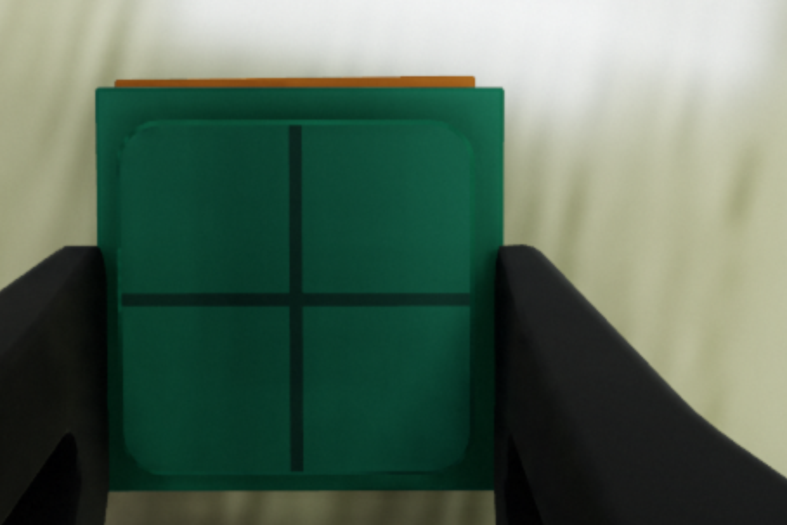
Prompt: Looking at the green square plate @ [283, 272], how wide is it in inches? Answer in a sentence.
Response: To fit around the green square plate @ [283, 272], the fingers should spread 1.2 inches.

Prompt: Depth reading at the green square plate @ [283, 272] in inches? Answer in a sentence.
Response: Looking through the camera, the green square plate @ [283, 272] is about 3.9 inches away.

